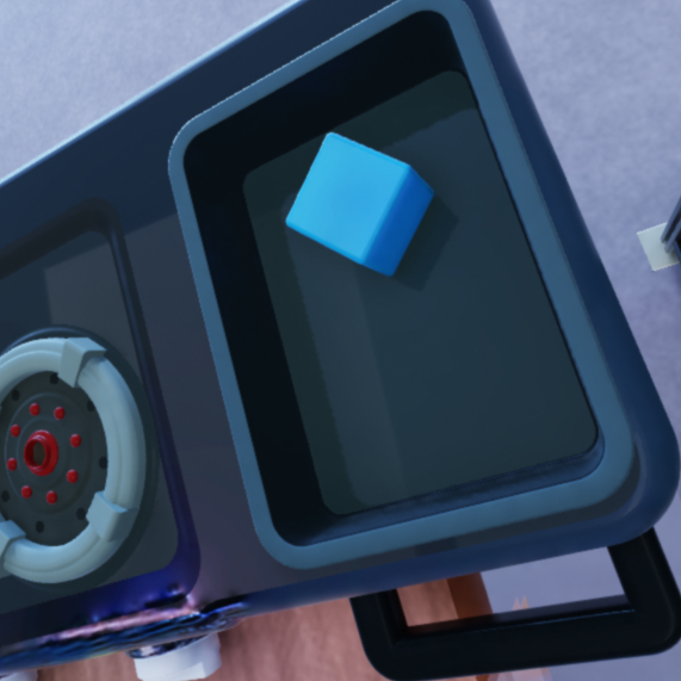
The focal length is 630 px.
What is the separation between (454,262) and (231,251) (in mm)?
74

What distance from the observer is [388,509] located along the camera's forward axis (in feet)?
0.641

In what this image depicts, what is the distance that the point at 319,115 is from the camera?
0.208 meters

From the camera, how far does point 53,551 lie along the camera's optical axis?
0.207 meters

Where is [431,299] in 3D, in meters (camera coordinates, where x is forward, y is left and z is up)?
(0.201, -0.029, 0.013)

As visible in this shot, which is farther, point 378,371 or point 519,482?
point 378,371

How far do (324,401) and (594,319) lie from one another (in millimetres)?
92

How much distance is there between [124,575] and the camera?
205mm

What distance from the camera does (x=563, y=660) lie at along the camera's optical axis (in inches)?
6.43

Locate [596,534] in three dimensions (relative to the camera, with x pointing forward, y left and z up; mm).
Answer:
(154, -59, -45)

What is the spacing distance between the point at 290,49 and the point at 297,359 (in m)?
0.100

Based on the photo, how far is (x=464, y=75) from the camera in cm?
20.1

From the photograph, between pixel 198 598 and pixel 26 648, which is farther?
pixel 26 648

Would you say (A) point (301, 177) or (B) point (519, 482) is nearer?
(B) point (519, 482)

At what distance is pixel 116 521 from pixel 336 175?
12.5cm

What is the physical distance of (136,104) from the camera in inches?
8.20

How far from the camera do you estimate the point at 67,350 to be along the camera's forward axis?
204 mm
